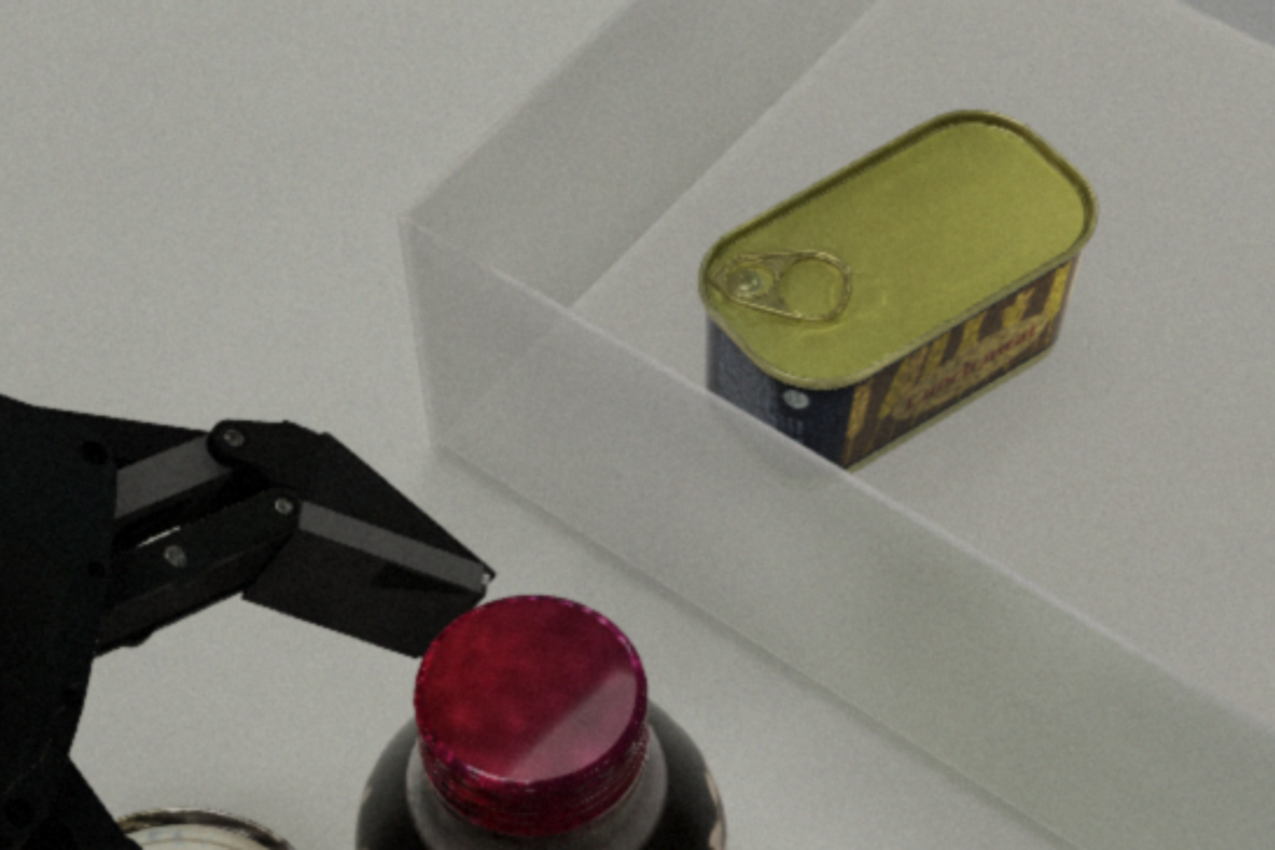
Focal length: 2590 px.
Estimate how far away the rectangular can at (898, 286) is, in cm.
68.4
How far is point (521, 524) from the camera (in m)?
0.686
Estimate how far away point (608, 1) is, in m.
0.788
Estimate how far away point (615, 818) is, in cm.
42.4
